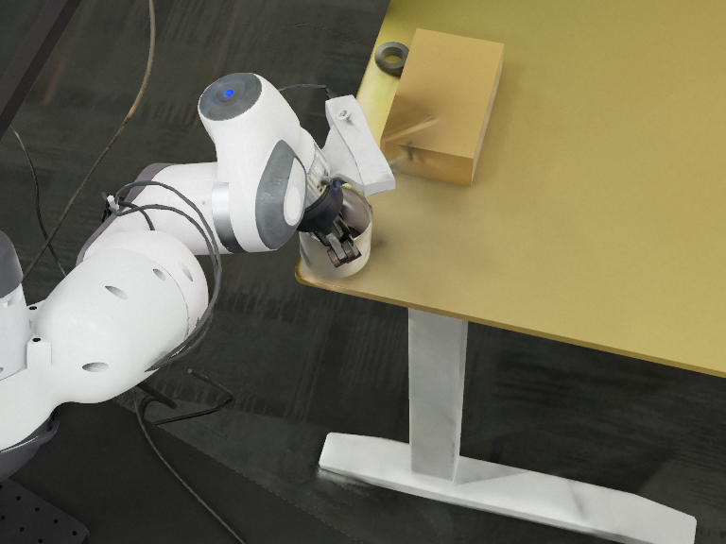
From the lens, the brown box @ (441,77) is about 1.74 metres away.
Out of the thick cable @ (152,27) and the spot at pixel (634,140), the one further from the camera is the spot at pixel (634,140).
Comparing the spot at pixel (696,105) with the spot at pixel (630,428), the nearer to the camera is the spot at pixel (696,105).
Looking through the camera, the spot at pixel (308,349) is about 2.34 metres away.
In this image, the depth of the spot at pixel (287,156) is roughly 1.30 metres.
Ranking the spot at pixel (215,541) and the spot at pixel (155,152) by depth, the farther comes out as the spot at pixel (155,152).
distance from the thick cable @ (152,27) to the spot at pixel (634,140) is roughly 0.72 metres
